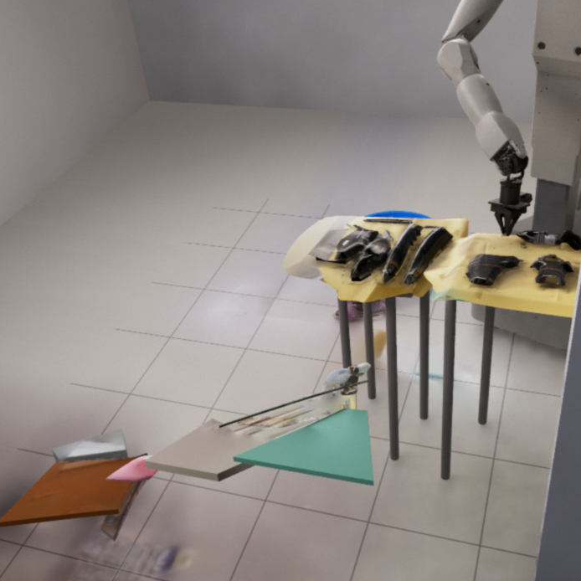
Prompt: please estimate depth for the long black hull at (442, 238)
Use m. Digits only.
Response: 2.30

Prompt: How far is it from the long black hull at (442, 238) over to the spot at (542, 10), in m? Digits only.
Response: 0.77

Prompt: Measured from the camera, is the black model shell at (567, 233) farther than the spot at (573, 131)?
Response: no

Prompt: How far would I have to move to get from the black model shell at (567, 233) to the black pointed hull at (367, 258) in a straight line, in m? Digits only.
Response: 0.58

